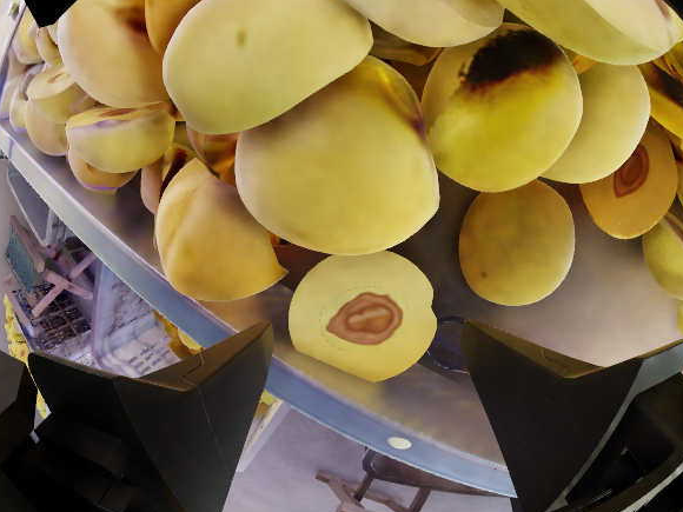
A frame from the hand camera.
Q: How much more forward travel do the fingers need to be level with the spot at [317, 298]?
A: 22 millimetres
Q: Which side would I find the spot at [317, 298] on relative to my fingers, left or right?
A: left
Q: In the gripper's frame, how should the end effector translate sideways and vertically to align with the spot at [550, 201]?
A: right: 78 millimetres and up: 51 millimetres
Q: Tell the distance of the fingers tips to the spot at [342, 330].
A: 23 millimetres
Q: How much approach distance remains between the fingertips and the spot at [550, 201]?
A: 13 millimetres
